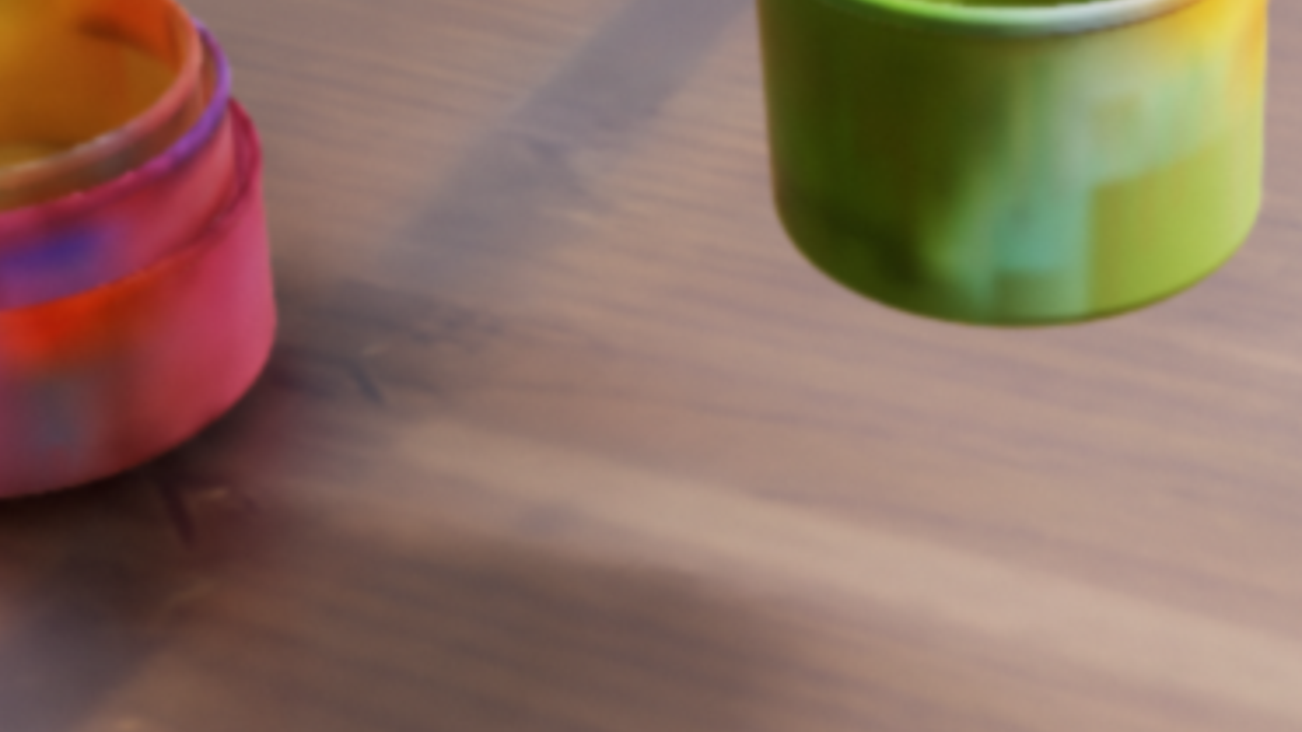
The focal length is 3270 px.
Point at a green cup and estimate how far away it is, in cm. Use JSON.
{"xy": [1111, 113], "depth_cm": 29.5}
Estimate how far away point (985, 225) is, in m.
0.300
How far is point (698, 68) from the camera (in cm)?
48.9
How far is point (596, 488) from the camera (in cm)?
40.1
